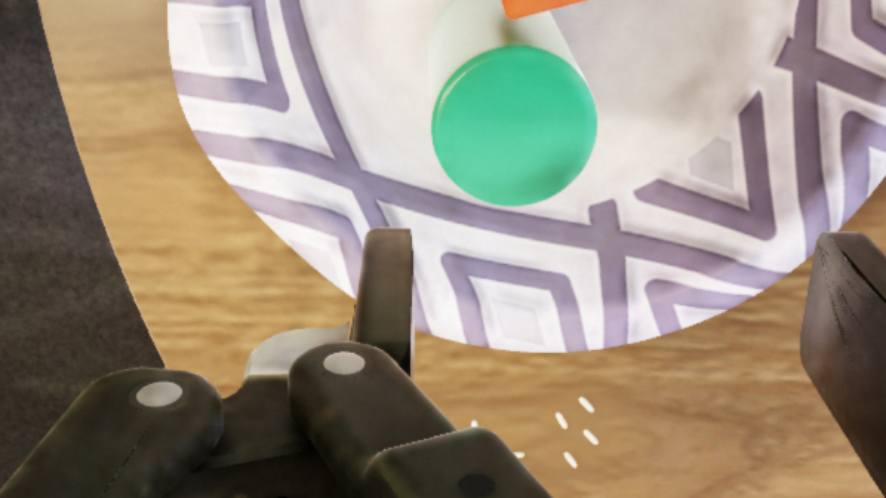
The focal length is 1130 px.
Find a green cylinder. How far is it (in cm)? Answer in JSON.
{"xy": [523, 85], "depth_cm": 19.2}
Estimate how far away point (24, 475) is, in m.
0.099
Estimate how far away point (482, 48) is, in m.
0.193
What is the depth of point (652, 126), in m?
0.259
